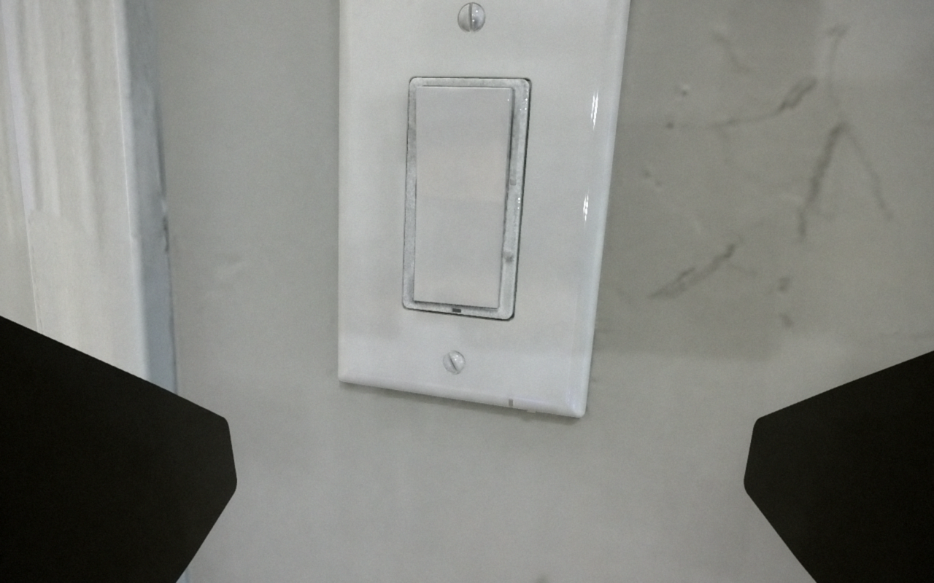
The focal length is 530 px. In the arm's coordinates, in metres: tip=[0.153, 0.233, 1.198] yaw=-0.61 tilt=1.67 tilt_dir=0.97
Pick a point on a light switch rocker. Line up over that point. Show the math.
Light switch rocker: pixel (477, 202)
Spot straight below the gripper: below the picture
Offset right in the picture ≈ -0.002 m
Offset up in the picture ≈ 0.079 m
Picture right, in the arm's axes = (cos(yaw), sin(yaw)) = (cos(-0.61), sin(-0.61)) = (0.820, -0.573)
Picture up, in the arm's axes = (-sin(yaw), cos(yaw)) = (0.573, 0.820)
Move = offset right × picture right + offset up × picture up = -0.002 × (0.820, -0.573) + 0.079 × (0.573, 0.820) = (0.044, 0.066) m
Goal = tip + move = (0.153, 0.233) + (0.044, 0.066) = (0.197, 0.299) m
Length of the move = √(0.044² + 0.066²) = 0.079 m
Lined up before the move (within 0.02 m)? 0.079 ≥ 0.02, so no
